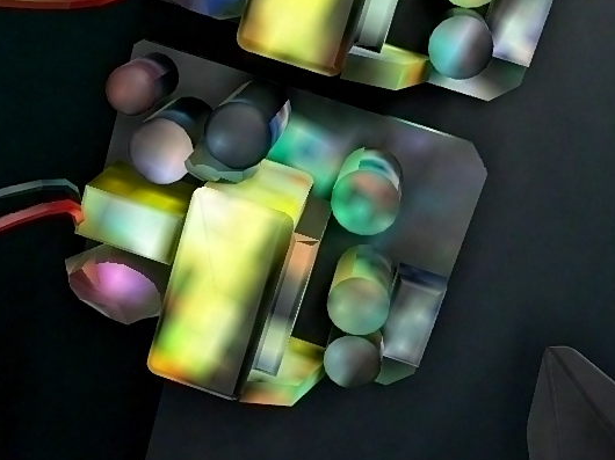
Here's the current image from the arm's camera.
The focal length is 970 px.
| camera depth of the circuit board at [292, 264] | 0.112 m. |
| the spot at pixel [113, 447] range from camera | 0.152 m. |
| depth to the spot at pixel [7, 60] | 0.134 m. |
| Distance (the circuit board at [292, 264], the spot at pixel [330, 131]) | 0.020 m. |
| the spot at pixel [330, 131] camera depth | 0.123 m. |
| viewer distance to the spot at pixel [499, 292] | 0.130 m. |
